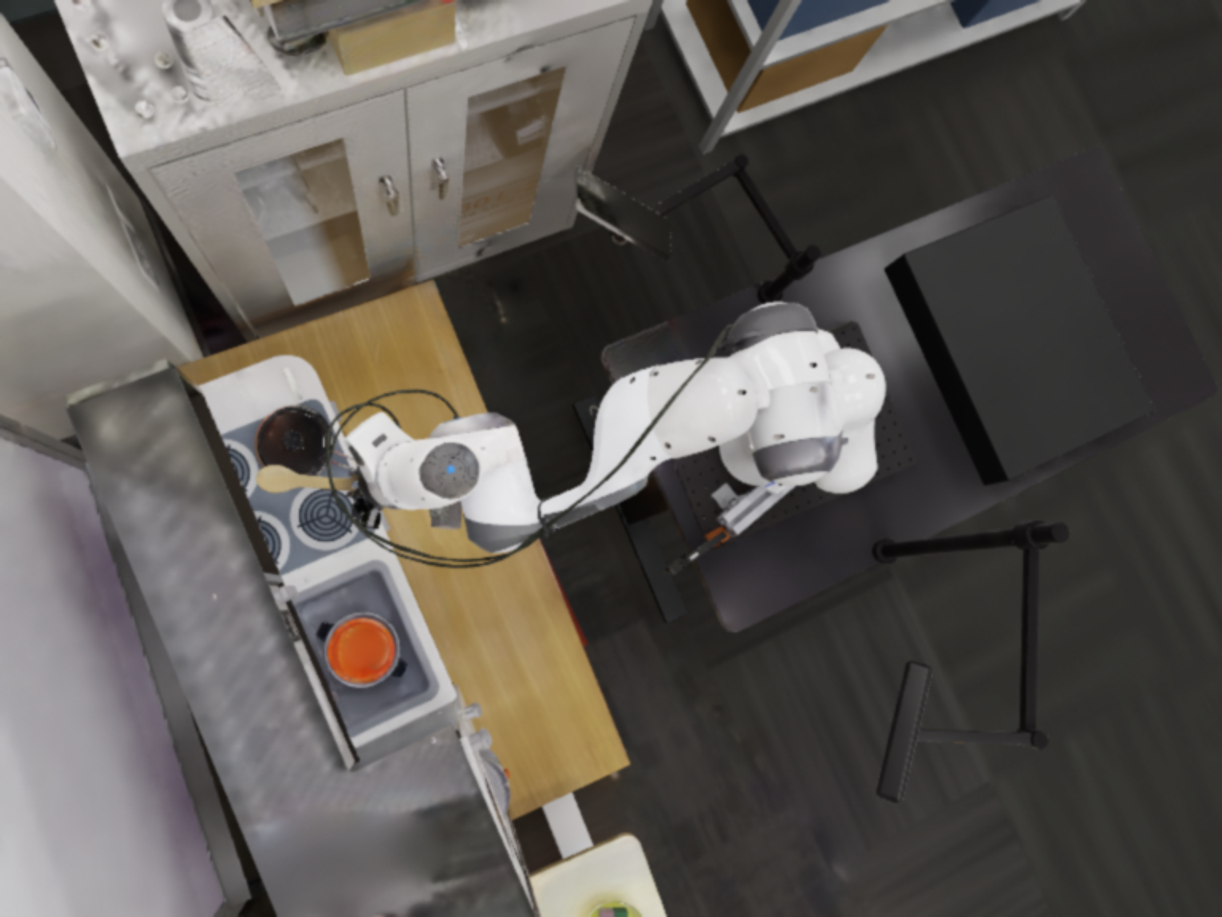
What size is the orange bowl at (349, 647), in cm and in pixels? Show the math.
Physical size ≈ 11.0 cm
Edge pixels: (327, 650), (394, 650)
Size in pixels = 394 - 327 = 67 px
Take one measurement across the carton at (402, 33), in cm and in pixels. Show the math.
Physical size ≈ 19.2 cm
Edge pixels: (335, 53), (454, 18)
Size in pixels = sqrt((454 - 335)^2 + (53 - 18)^2) = 124 px
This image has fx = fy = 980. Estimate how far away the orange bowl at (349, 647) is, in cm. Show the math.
Distance from the camera = focal length * physical size / size in pixels = 980 * 11.0 / 67 = 160.9 cm
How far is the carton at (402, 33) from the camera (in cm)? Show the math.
Distance from the camera = focal length * physical size / size in pixels = 980 * 19.2 / 124 = 151.7 cm
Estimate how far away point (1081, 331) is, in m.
1.936
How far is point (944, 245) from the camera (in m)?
1.911
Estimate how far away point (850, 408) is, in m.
1.205
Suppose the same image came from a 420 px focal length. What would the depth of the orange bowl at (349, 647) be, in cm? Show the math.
Distance from the camera = focal length * physical size / size in pixels = 420 * 11.0 / 67 = 69.0 cm
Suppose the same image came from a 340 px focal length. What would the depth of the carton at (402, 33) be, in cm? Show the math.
Distance from the camera = focal length * physical size / size in pixels = 340 * 19.2 / 124 = 52.6 cm
